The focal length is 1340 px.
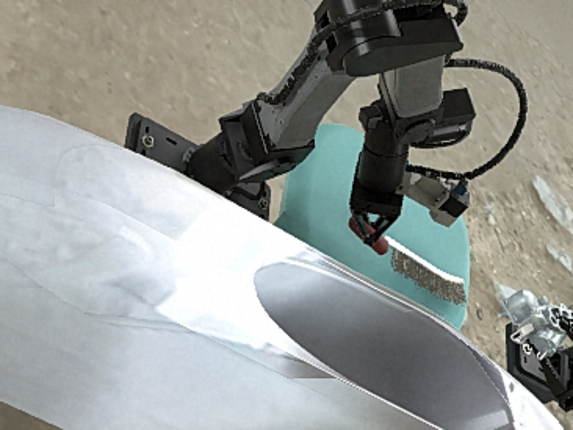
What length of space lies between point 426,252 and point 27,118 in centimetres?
96.5

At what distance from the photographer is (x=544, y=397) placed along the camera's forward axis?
1965 millimetres

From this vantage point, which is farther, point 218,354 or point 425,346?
point 425,346

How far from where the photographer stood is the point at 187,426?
1.00 m

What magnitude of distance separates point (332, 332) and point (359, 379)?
0.239 feet

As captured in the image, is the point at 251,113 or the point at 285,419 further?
the point at 251,113

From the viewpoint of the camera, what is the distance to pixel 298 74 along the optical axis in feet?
4.58

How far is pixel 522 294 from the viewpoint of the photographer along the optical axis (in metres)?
1.60

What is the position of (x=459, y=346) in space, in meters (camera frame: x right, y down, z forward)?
(0.153, 0.117, 1.189)

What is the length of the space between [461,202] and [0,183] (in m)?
0.85

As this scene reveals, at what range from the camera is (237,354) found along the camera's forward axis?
0.98m

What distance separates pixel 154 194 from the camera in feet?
3.29

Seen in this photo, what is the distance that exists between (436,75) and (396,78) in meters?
0.04

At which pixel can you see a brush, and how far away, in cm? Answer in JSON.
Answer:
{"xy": [414, 269], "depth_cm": 178.2}

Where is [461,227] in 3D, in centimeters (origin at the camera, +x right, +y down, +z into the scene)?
(25.1, 1.8, 192.8)

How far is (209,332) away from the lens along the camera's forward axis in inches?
38.03

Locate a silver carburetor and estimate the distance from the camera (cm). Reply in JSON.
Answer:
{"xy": [536, 335], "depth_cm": 158.3}

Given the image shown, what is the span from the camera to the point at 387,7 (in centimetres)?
126.3
